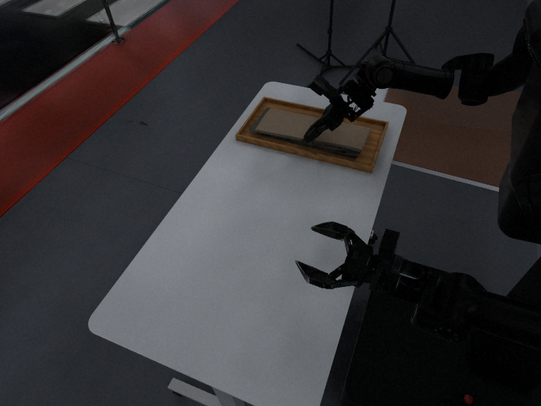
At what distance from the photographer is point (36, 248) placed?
6.970 feet

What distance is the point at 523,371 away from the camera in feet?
3.745

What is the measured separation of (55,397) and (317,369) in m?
1.326

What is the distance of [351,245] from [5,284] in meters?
1.951

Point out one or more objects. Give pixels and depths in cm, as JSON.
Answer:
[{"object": "wooden tray wall", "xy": [304, 107], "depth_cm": 149.1}, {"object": "tripod", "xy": [330, 32], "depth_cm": 295.7}]

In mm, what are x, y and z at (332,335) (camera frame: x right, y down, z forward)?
(148, 314, 910)

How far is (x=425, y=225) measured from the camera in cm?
208.3

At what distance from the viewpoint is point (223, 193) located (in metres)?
1.230

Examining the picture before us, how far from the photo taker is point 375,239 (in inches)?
78.81

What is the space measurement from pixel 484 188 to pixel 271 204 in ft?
5.353

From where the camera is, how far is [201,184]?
126.2 cm

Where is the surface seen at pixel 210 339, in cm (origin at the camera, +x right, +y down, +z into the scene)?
(-14.2, 32.6, 91.5)

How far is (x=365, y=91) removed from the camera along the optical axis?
1.108 meters

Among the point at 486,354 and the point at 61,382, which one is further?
the point at 61,382

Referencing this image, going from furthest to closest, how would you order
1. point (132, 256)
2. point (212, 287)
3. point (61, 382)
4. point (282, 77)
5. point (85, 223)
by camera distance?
point (282, 77) > point (85, 223) > point (132, 256) > point (61, 382) > point (212, 287)

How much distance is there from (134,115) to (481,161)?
243.8cm

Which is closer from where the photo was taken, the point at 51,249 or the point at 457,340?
the point at 457,340

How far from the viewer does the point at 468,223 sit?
2077mm
